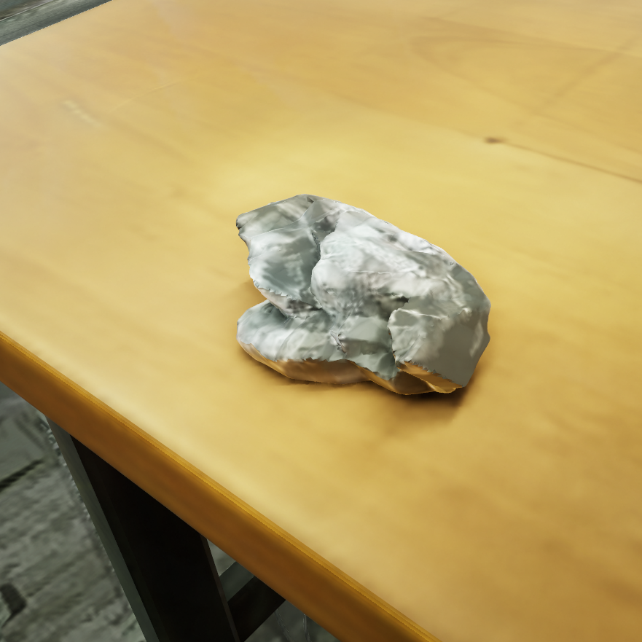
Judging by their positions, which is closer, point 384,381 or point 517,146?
point 384,381

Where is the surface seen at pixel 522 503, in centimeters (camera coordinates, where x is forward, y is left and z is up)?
(15.7, -3.6, -3.3)

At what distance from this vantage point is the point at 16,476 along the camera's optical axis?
134.6 centimetres

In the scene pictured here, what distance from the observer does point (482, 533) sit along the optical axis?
0.501ft

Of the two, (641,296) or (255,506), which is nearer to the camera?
(255,506)

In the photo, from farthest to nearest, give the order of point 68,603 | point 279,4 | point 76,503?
point 76,503, point 68,603, point 279,4

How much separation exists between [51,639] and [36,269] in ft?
3.332

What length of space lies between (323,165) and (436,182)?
0.036 meters

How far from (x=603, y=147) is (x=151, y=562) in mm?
305

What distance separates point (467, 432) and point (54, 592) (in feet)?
3.701

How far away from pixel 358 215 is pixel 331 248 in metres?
0.014

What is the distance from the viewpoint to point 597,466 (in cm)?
16.2

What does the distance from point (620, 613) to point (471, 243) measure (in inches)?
4.21

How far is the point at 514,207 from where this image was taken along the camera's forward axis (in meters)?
0.233

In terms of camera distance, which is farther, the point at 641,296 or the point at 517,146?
the point at 517,146

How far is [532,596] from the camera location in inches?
5.61

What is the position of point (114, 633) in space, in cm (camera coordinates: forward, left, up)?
(111.5, 26.3, -39.9)

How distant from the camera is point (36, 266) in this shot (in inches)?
9.26

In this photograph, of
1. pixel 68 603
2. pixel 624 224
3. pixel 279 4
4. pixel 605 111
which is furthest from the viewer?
pixel 68 603

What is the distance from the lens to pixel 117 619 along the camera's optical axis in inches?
44.54

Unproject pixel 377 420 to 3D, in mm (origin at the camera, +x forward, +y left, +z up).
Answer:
(177, -11, -20)

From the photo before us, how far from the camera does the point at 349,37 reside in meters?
0.340

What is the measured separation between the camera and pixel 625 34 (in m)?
0.313
